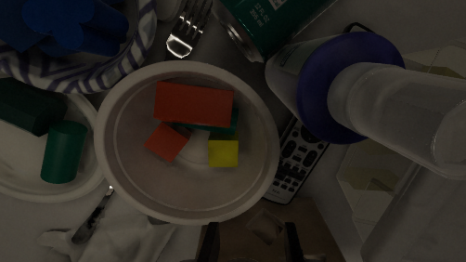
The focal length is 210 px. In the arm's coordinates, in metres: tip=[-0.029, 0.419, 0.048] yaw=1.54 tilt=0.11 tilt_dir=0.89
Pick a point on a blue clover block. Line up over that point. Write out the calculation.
Blue clover block: at (79, 16)
Spot straight below the gripper: (246, 162)
Gap right in the picture ≈ -0.101 m
Gap up in the picture ≈ 0.132 m
Picture right, in the arm's axes = (cos(yaw), sin(yaw)) = (cos(1.54), sin(1.54)) = (0.031, 1.000)
Picture up, in the arm's axes = (-sin(yaw), cos(yaw)) = (-1.000, 0.031)
Move = gap right × picture right + gap up × picture up = -0.101 × (0.031, 1.000) + 0.132 × (-1.000, 0.031) = (-0.135, -0.097) m
New position = tip + move = (-0.029, 0.419) + (-0.135, -0.097) = (-0.164, 0.322) m
Length of the move = √((-0.135)² + (-0.097)²) = 0.166 m
Lined up before moving (within 0.02 m)? 0.166 ≥ 0.02, so no
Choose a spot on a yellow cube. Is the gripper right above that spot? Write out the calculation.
Yellow cube: at (223, 144)
Spot straight below the gripper: (246, 162)
Gap right in the picture ≈ -0.023 m
Gap up in the picture ≈ 0.029 m
Picture right, in the arm's axes = (cos(yaw), sin(yaw)) = (cos(1.54), sin(1.54)) = (0.031, 1.000)
Picture up, in the arm's axes = (-sin(yaw), cos(yaw)) = (-1.000, 0.031)
Move = gap right × picture right + gap up × picture up = -0.023 × (0.031, 1.000) + 0.029 × (-1.000, 0.031) = (-0.030, -0.022) m
New position = tip + move = (-0.029, 0.419) + (-0.030, -0.022) = (-0.059, 0.397) m
Length of the move = √((-0.030)² + (-0.022)²) = 0.037 m
Lined up (within 0.02 m)? 0.037 ≥ 0.02, so no
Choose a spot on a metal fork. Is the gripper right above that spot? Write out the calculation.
Metal fork: at (179, 50)
Spot straight below the gripper: (246, 162)
Gap right in the picture ≈ -0.061 m
Gap up in the picture ≈ 0.114 m
Picture right, in the arm's axes = (cos(yaw), sin(yaw)) = (cos(1.54), sin(1.54)) = (0.031, 1.000)
Picture up, in the arm's axes = (-sin(yaw), cos(yaw)) = (-1.000, 0.031)
Move = gap right × picture right + gap up × picture up = -0.061 × (0.031, 1.000) + 0.114 × (-1.000, 0.031) = (-0.116, -0.057) m
New position = tip + move = (-0.029, 0.419) + (-0.116, -0.057) = (-0.145, 0.362) m
Length of the move = √((-0.116)² + (-0.057)²) = 0.129 m
Lined up (within 0.02 m)? 0.129 ≥ 0.02, so no
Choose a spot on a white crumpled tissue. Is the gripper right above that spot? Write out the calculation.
White crumpled tissue: at (125, 255)
Spot straight below the gripper: (246, 162)
Gap right in the picture ≈ -0.158 m
Gap up in the picture ≈ -0.127 m
Picture right, in the arm's axes = (cos(yaw), sin(yaw)) = (cos(1.54), sin(1.54)) = (0.031, 1.000)
Picture up, in the arm's axes = (-sin(yaw), cos(yaw)) = (-1.000, 0.031)
Move = gap right × picture right + gap up × picture up = -0.158 × (0.031, 1.000) + (-0.127) × (-1.000, 0.031) = (0.122, -0.162) m
New position = tip + move = (-0.029, 0.419) + (0.122, -0.162) = (0.093, 0.257) m
Length of the move = √(0.122² + (-0.162)²) = 0.203 m
Lined up (within 0.02 m)? 0.203 ≥ 0.02, so no
